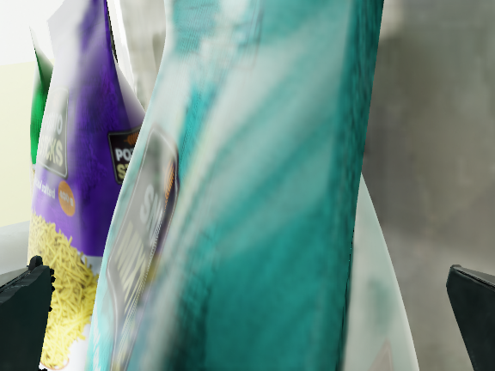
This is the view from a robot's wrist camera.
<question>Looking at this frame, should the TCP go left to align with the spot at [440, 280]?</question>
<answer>No</answer>
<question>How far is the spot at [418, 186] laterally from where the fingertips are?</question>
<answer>Right 10.5 centimeters</answer>
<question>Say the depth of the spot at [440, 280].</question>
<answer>27.3 centimeters</answer>
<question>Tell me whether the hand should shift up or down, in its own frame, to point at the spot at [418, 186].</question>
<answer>Down</answer>
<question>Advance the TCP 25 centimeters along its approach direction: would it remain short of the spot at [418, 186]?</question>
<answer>No</answer>
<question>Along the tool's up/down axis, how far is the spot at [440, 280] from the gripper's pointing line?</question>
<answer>Down 10.0 centimeters</answer>
